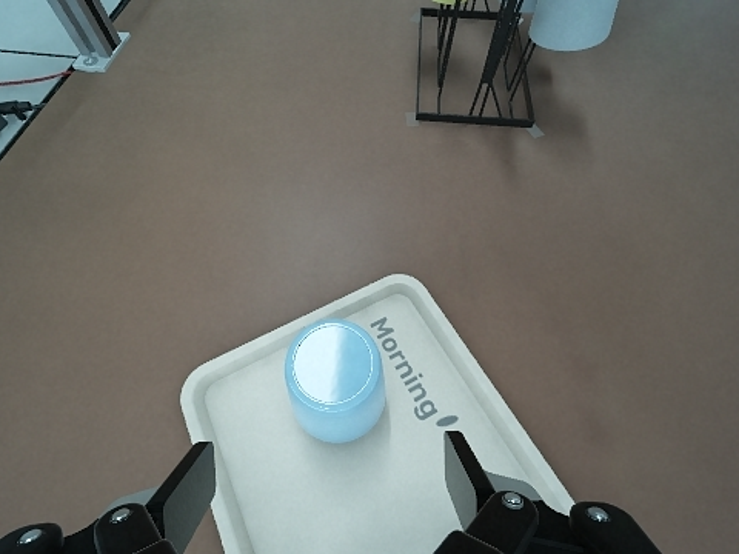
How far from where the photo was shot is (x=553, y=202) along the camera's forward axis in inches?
15.62

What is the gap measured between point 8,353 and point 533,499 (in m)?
0.396

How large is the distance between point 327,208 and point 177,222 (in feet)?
0.490

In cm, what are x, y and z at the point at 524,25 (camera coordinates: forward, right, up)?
(55.2, 22.0, 36.0)

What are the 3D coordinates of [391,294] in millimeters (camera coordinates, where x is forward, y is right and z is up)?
(333, 19, -16)

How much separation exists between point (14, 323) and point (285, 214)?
253 millimetres

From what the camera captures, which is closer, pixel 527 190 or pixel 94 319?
pixel 94 319

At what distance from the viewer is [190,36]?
522 millimetres

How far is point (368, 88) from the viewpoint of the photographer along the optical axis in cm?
47.7

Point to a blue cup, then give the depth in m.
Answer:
[334, 379], 0.219 m

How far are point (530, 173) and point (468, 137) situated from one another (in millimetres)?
80

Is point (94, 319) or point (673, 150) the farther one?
point (673, 150)

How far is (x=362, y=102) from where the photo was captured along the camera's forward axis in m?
0.464

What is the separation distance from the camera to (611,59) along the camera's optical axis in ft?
1.699

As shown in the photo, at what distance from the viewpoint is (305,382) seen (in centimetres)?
21.7

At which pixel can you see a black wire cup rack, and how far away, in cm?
[501, 48], 37.4 cm

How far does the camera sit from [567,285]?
351mm

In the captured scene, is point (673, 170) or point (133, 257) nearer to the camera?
point (133, 257)

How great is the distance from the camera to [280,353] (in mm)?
306
